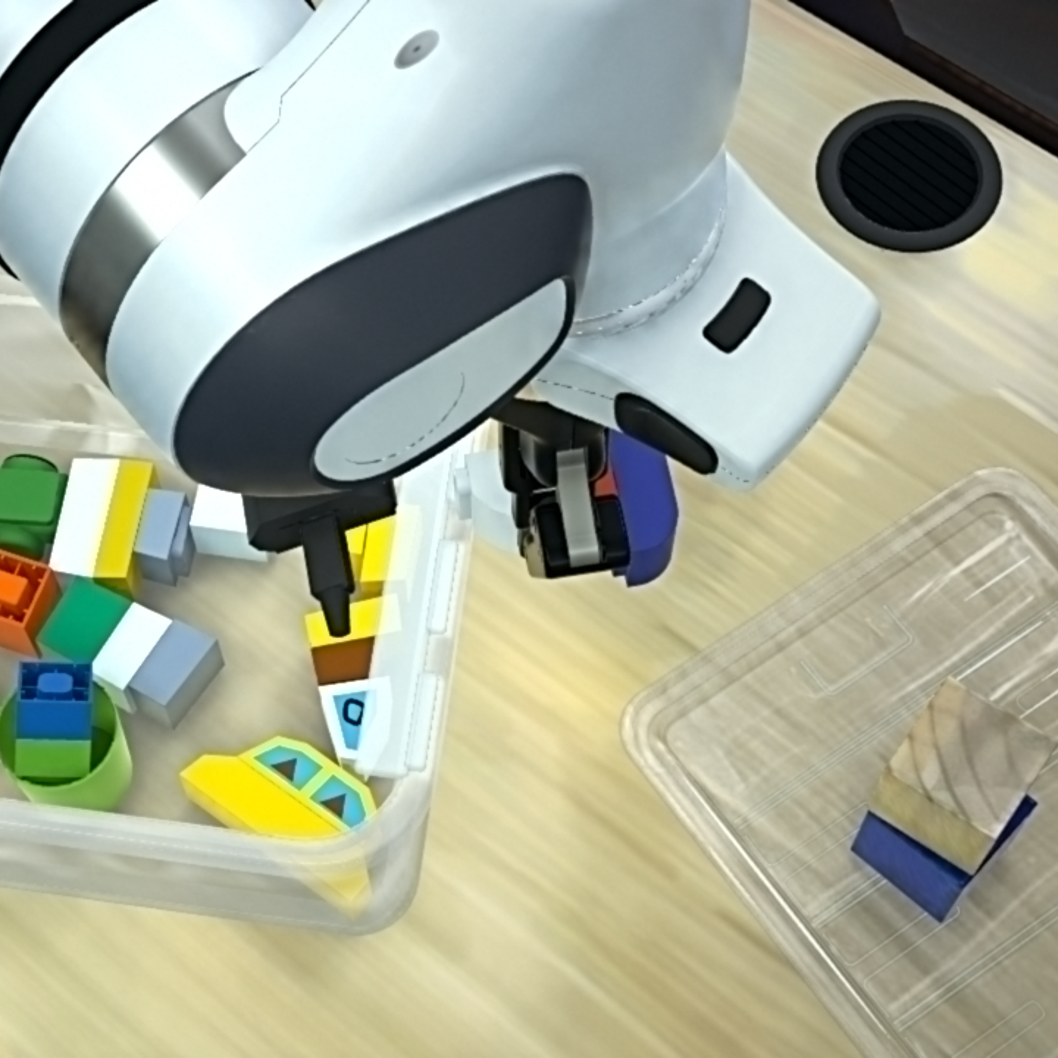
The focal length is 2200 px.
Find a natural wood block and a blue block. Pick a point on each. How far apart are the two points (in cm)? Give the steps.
Natural wood block: pixel (983, 748), depth ≈ 86.5 cm
Blue block: pixel (920, 873), depth ≈ 91.3 cm
Gap in the image plane ≈ 5.8 cm
Depth gap = 91.3 − 86.5 = 4.8 cm
Distance = √(gap in the image plane² + depth gap²) = √(5.8² + 4.8²) = 7.5 cm
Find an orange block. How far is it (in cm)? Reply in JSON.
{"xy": [28, 594], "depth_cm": 101.1}
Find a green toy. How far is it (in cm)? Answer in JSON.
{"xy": [28, 504], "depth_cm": 102.8}
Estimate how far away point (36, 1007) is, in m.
0.961
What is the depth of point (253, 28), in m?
0.493
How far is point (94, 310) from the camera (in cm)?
49.3
